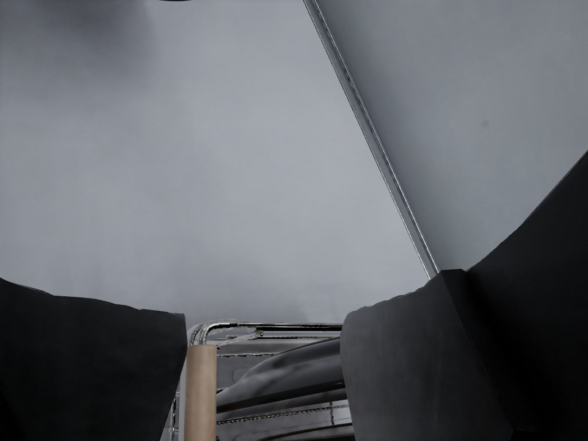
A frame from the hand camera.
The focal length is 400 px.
Which object has the greater depth, the spot at pixel (39, 317) or the wire dish rack at (202, 382)?
The wire dish rack at (202, 382)
I want to know how far the spot at pixel (43, 1) is from the camera.
About 40.5 centimeters
Tell me the distance from the viewpoint to the spot at pixel (192, 310).
About 39.4 centimeters
From the camera's point of view, how much farther is the spot at pixel (138, 291) than the spot at pixel (129, 348)?
About 30.0 centimeters
How far is the spot at pixel (224, 214) from the wire dish rack at (202, 382)?
About 27.9 centimeters
Calculate the distance from the spot at pixel (138, 291) to the spot at pixel (39, 317).
About 34.9 centimeters
Range to the spot at pixel (224, 214)?
About 45.1 centimeters
